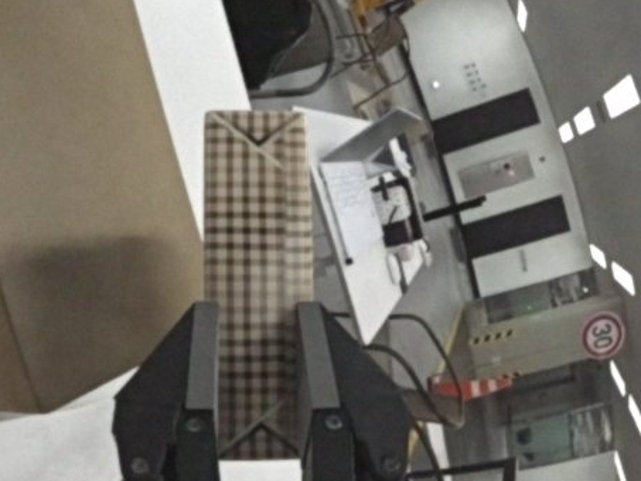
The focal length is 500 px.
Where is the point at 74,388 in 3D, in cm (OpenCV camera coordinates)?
(-9.6, 6.2, 17.7)

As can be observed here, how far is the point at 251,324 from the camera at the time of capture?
131 mm

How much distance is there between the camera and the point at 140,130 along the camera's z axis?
0.256 meters

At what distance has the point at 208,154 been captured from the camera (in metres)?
0.137

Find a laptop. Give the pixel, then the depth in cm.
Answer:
(347, 184), 130.3 cm

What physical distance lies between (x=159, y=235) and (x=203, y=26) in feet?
1.481

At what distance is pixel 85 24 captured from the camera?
229mm

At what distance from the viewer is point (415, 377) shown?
5.862ft

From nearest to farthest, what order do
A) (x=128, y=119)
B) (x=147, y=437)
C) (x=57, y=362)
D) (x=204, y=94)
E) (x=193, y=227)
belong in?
(x=147, y=437) → (x=57, y=362) → (x=128, y=119) → (x=193, y=227) → (x=204, y=94)

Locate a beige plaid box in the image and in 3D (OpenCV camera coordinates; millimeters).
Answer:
(279, 246), at (-11, 2, 135)

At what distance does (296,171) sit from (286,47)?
127.0cm

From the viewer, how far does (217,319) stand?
124 millimetres

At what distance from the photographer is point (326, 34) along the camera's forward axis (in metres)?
1.503

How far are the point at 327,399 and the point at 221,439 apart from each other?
39 millimetres

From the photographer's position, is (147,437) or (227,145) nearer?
(147,437)

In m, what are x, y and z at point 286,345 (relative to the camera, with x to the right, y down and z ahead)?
(-0.009, 0.028, 0.132)

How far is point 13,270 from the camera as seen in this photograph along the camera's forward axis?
163 mm

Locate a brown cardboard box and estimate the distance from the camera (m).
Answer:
(85,286), 0.196 m

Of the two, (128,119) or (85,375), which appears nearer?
(85,375)

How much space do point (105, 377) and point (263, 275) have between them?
0.109 meters
